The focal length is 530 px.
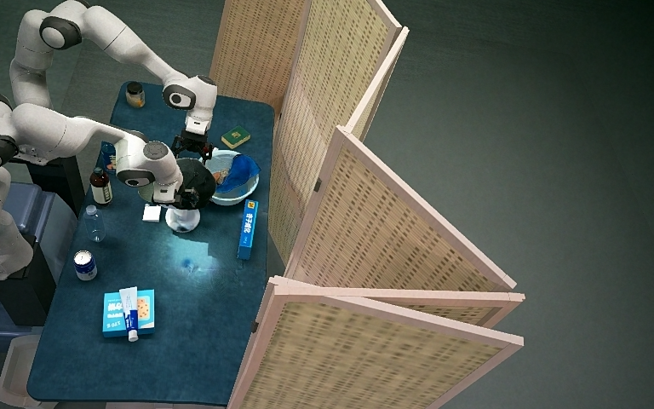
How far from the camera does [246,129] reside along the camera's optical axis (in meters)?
2.445

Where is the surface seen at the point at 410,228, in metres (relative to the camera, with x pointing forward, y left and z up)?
(1.220, -0.193, -0.056)

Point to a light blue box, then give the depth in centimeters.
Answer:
(112, 329), 174.8 centimeters

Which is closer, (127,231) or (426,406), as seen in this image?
(426,406)

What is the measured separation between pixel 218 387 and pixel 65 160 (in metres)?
1.117

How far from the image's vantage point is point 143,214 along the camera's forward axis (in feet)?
6.814

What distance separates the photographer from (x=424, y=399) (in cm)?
130.4

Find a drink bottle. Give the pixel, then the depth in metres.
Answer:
(98,192), 1.965 metres

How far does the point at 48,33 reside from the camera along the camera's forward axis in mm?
1612

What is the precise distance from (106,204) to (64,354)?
578 millimetres

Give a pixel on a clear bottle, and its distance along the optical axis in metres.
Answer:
[97,234], 1.925 metres

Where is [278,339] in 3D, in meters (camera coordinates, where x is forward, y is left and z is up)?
(1.164, 0.105, -0.296)

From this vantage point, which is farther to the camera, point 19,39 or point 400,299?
point 19,39

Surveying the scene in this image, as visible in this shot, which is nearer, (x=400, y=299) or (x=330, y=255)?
(x=400, y=299)

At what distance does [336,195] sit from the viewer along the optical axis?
53.56 inches

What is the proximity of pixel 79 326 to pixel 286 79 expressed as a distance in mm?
1706

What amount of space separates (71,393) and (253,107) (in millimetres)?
1438

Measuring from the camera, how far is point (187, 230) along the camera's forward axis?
6.793ft

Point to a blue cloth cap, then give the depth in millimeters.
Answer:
(237,176), 2189 millimeters

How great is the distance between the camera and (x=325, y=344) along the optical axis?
1.148 meters

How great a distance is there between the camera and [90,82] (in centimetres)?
341.2
